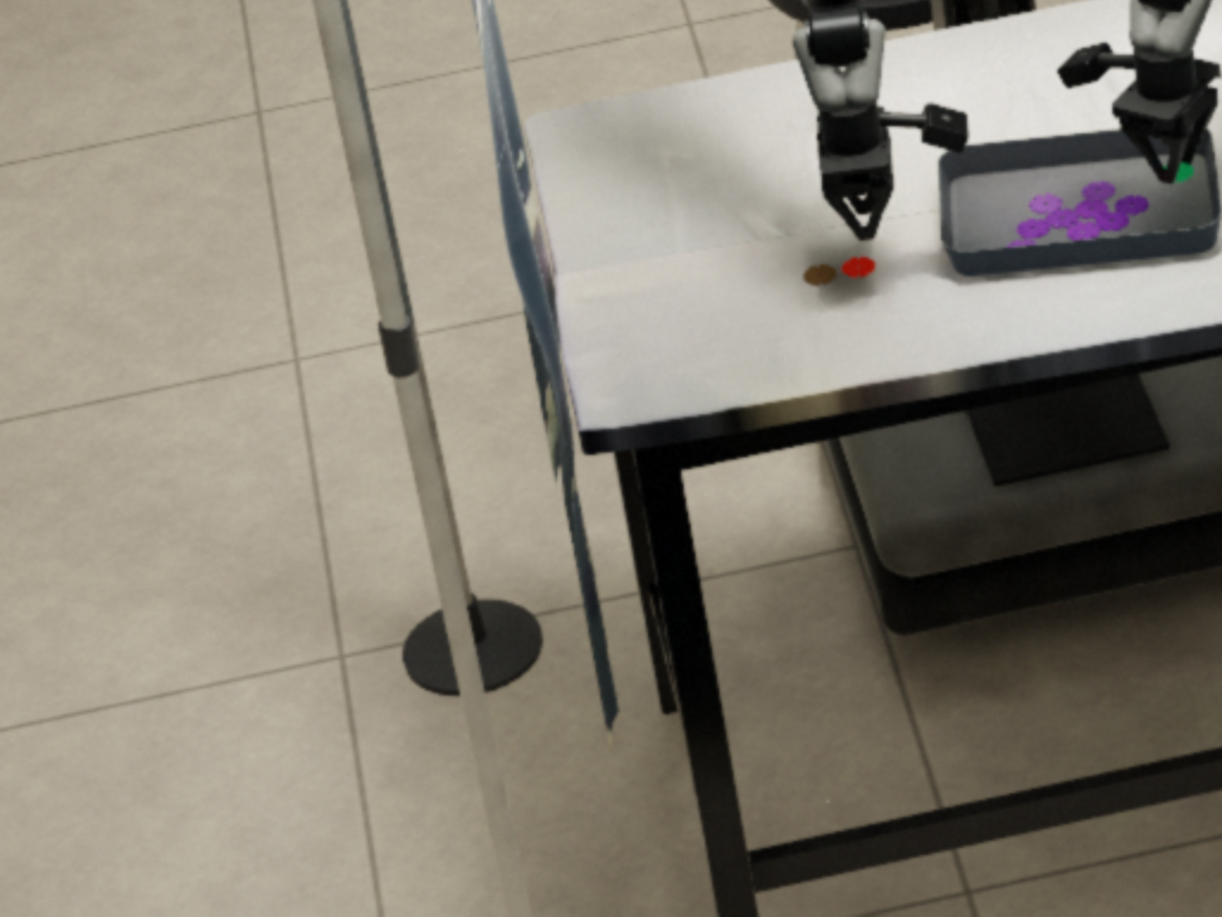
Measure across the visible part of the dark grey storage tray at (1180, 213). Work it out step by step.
Actual size ≈ 27.0 cm
Edges: (941, 213), (1219, 185)
Size in pixels = √((1219 - 941)² + (213 - 185)²) = 279 px
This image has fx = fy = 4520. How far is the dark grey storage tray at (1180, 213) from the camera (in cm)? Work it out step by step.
Distance from the camera = focal length × actual size / size in pixels = 4520 × 27.0 / 279 = 437.4 cm
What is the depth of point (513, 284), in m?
5.727
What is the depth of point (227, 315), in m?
5.751
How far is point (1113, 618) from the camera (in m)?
5.018
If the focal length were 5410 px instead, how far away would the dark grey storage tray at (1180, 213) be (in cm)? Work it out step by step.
Distance from the camera = focal length × actual size / size in pixels = 5410 × 27.0 / 279 = 523.5 cm
